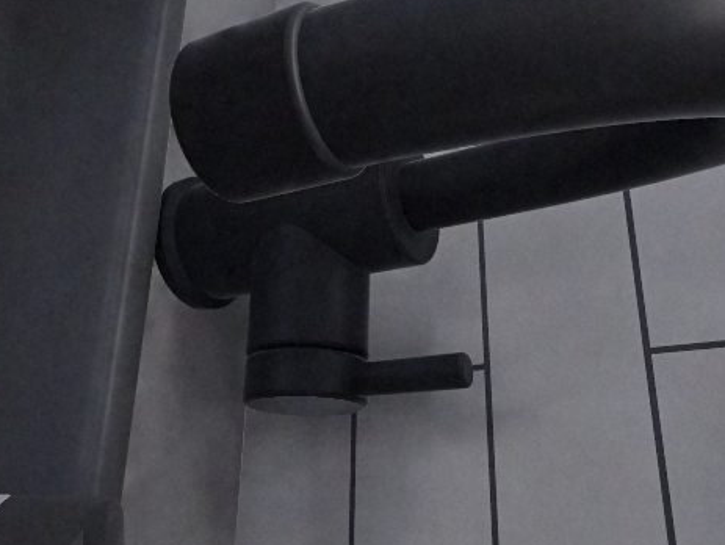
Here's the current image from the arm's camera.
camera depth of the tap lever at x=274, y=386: 16.0 cm
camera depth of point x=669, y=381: 16.1 cm
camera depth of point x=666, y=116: 7.5 cm
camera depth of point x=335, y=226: 16.8 cm
